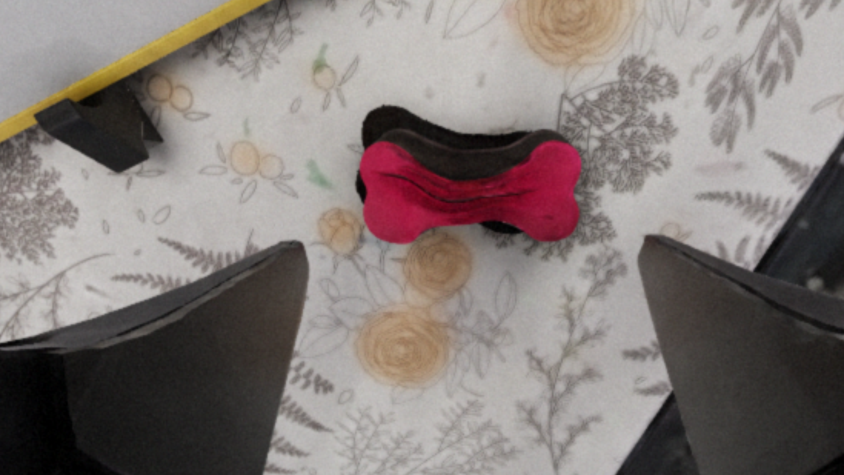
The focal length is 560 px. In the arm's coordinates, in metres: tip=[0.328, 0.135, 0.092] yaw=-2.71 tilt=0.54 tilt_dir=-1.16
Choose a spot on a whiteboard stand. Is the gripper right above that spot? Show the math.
Whiteboard stand: pixel (94, 122)
Spot straight below the gripper: (468, 185)
Gap right in the picture ≈ -0.113 m
Gap up in the picture ≈ 0.025 m
Picture right, in the arm's axes = (cos(yaw), sin(yaw)) = (cos(-2.71), sin(-2.71)) = (-0.908, -0.418)
Picture up, in the arm's axes = (-sin(yaw), cos(yaw)) = (0.418, -0.908)
Move = gap right × picture right + gap up × picture up = -0.113 × (-0.908, -0.418) + 0.025 × (0.418, -0.908) = (0.113, 0.025) m
New position = tip + move = (0.328, 0.135) + (0.113, 0.025) = (0.441, 0.160) m
Distance to move = √(0.113² + 0.025²) = 0.116 m
Lined up (within 0.02 m)? 0.116 ≥ 0.02, so no
